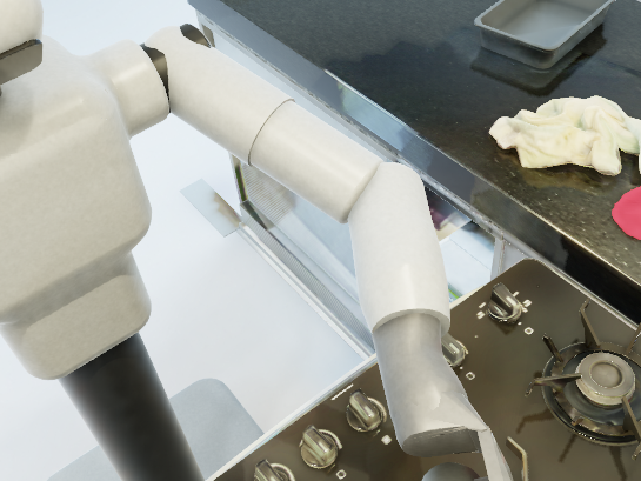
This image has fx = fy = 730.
In this image, the depth of pixel (339, 459) is roughly 91.1 cm.
The grey rectangular container at (527, 13) appears at a camera distance of 147.3 cm.
Measured from the camera, the burner grate at (589, 345) is 96.5 cm away.
